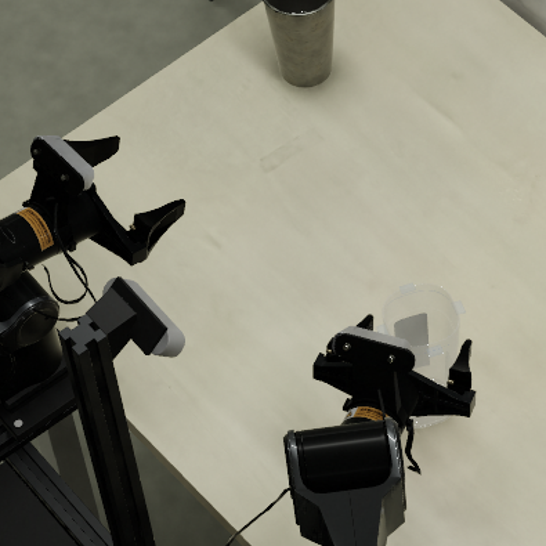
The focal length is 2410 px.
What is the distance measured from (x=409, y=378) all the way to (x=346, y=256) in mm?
339

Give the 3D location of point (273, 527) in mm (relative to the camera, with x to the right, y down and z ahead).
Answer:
(0, 262, 2481)

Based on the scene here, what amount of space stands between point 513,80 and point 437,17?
5.22 inches

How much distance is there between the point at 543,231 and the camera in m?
2.670

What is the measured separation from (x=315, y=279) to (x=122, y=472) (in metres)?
0.534

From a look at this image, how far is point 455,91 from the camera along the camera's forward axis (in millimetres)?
2792

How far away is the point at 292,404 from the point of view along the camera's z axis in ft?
8.413

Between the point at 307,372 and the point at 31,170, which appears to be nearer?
the point at 307,372

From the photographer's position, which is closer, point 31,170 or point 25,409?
point 25,409

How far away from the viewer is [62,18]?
389.8 centimetres

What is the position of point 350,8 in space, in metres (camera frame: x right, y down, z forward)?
(0.092, -0.315, 2.876)

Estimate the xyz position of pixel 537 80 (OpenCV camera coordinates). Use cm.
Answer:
(30.6, -22.3, 279.3)

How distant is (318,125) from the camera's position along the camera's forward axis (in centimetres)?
277.9

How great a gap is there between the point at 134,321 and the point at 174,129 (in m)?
0.788

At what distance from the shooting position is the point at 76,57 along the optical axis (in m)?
3.849

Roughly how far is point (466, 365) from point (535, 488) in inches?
7.37

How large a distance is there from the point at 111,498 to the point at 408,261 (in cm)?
58.5

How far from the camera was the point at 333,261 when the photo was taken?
266.7 centimetres

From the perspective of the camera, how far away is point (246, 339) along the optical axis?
8.583ft

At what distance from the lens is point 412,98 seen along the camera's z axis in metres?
2.791
